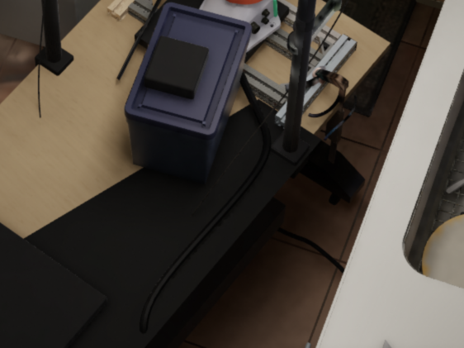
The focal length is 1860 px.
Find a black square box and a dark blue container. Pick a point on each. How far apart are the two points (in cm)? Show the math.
Black square box: pixel (168, 59), depth ~ 391.1 cm
Dark blue container: pixel (176, 23), depth ~ 400.9 cm
Difference in the image plane ~ 7.9 cm
Depth difference = 400.9 - 391.1 = 9.8 cm
Total distance = sqrt(difference in the image plane**2 + depth difference**2) = sqrt(7.9**2 + 9.8**2) = 12.6 cm
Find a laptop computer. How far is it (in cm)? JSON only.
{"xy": [22, 304], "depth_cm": 386.6}
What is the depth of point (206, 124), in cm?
388.3
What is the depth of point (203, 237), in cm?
397.6
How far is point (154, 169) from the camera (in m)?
4.074
